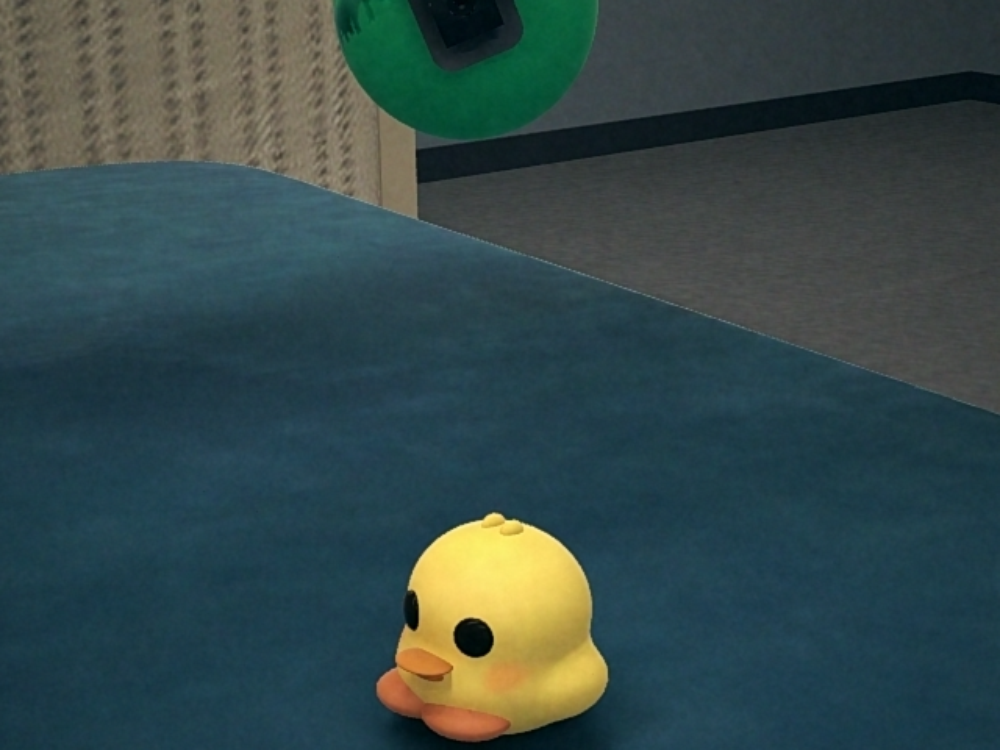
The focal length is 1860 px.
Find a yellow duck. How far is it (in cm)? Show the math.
Pixel: (527, 605)
Edges: (471, 740), (541, 531)
Size in pixels = sqrt((541 - 471)^2 + (740 - 531)^2) = 220 px
Real size: about 3.4 cm
Distance = focal length * real size / size in pixels = 1860 * 3.4 / 220 = 28.7 cm
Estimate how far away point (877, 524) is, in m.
0.371
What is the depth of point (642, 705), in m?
0.300
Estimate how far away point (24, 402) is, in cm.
45.6
